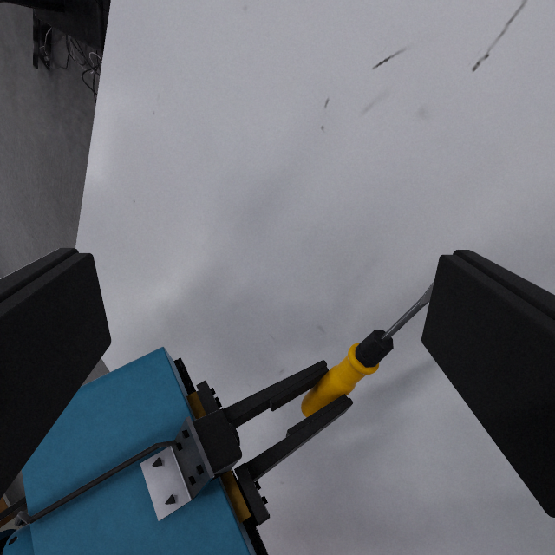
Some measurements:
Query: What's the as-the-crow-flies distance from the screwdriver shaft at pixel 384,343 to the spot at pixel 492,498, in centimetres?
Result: 18.4 cm
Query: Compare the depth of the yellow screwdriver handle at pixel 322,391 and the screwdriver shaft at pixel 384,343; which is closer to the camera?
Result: the screwdriver shaft
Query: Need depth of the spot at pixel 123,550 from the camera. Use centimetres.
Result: 15.2 cm
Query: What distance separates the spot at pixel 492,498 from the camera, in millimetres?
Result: 254 mm
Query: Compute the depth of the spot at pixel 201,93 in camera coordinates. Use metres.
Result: 0.302 m
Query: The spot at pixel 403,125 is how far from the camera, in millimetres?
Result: 208 mm
